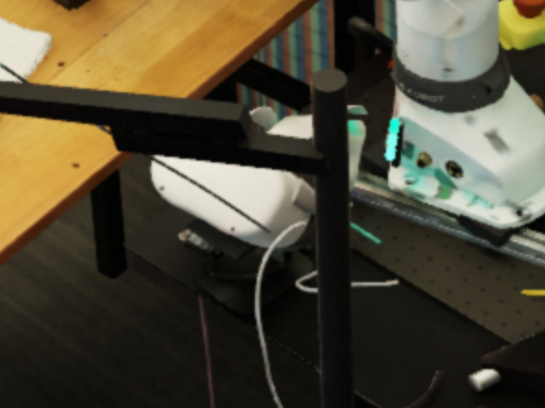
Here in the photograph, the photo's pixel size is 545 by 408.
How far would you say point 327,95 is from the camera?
2.956 m

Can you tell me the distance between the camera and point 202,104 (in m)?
3.020

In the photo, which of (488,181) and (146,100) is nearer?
(146,100)

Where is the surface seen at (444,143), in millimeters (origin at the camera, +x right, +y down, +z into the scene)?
(187, -66, 3455)

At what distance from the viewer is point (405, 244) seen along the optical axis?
3.498 metres

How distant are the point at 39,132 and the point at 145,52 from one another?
0.571ft

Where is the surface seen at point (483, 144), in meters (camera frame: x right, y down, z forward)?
(0.228, -0.064, 3.438)

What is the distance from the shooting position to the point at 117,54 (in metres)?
3.615

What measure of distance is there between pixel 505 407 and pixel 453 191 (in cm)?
28.2

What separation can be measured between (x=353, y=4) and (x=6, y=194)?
0.634 m

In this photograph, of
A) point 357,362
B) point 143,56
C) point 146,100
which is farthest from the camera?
point 143,56

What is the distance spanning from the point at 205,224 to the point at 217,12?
35.3 cm

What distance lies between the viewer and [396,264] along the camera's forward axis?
11.399 feet

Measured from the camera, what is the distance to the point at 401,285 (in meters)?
3.469

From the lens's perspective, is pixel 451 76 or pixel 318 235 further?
pixel 451 76

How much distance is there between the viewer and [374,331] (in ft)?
11.213

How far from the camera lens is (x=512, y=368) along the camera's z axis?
3.327 m

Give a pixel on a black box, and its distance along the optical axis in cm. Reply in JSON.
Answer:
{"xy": [544, 368], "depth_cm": 332.4}
